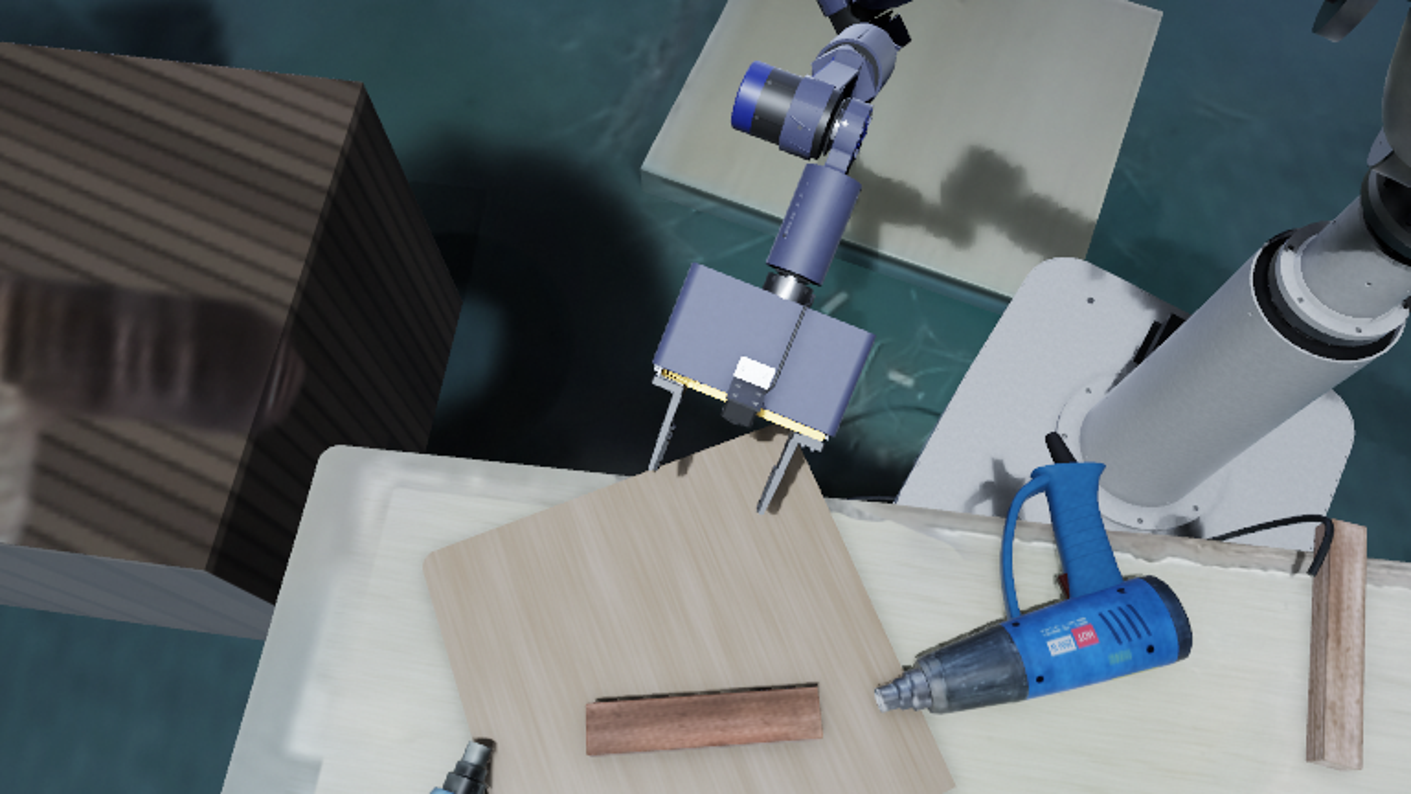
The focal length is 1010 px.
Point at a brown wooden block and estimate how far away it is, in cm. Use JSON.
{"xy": [1329, 600], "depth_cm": 87.5}
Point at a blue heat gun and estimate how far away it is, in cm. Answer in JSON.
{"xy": [1007, 671], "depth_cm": 81.7}
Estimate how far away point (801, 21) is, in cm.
213.1
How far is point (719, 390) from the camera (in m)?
0.760
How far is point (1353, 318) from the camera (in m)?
1.009
